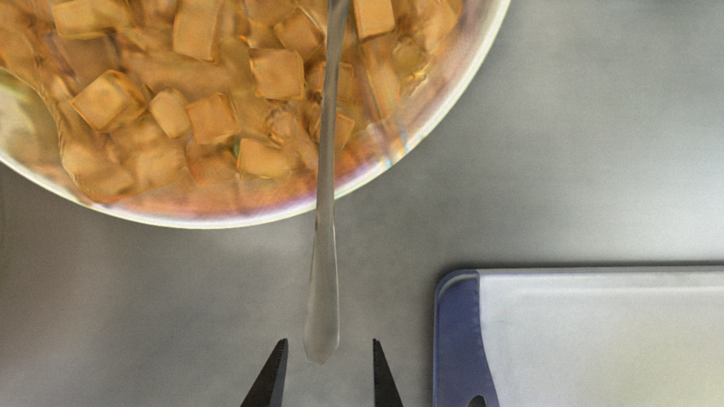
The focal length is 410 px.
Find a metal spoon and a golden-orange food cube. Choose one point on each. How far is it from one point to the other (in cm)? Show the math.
Metal spoon: pixel (320, 337), depth ≈ 16.6 cm
Golden-orange food cube: pixel (369, 14), depth ≈ 16.6 cm
Difference in the image plane ≈ 13.4 cm
Depth difference = 16.6 − 16.6 = 0.0 cm
Distance = √(difference in the image plane² + depth difference²) = √(13.4² + 0.0²) = 13.4 cm
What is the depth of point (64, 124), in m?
0.168
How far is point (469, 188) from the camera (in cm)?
21.4
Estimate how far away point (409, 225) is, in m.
0.216
